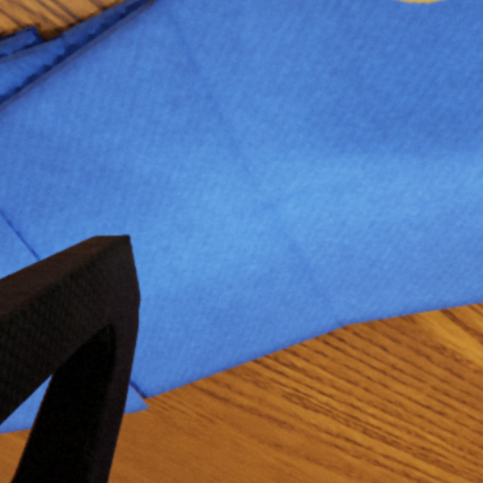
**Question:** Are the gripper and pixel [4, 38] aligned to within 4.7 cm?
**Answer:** No

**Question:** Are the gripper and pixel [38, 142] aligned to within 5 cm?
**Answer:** No

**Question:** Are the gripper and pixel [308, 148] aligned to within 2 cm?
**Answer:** No

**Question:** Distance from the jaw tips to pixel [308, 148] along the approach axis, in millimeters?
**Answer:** Roughly 142 mm

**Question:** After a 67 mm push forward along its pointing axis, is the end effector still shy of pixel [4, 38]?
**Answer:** Yes

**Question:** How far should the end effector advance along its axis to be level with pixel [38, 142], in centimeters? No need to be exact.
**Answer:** Roughly 14 cm

